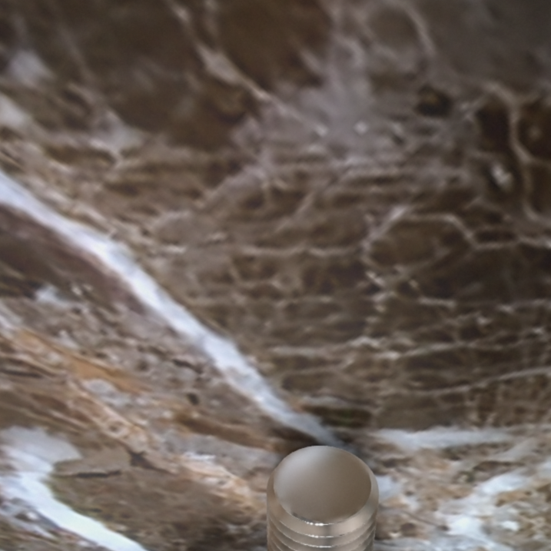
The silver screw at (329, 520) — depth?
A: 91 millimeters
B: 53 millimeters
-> A: 91 millimeters
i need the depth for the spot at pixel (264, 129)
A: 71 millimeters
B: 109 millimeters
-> A: 71 millimeters
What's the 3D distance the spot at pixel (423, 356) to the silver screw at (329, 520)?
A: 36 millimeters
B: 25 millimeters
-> B: 25 millimeters
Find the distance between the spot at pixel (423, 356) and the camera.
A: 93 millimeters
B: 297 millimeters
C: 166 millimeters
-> A: 93 millimeters
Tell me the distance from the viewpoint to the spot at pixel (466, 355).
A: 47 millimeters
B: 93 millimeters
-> B: 93 millimeters
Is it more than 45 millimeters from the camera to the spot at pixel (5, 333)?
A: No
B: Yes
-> B: Yes
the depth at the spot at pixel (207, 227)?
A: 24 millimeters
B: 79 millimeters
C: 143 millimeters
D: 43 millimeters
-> B: 79 millimeters
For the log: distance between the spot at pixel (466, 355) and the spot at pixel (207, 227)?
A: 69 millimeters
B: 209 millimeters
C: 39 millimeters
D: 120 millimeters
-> C: 39 millimeters
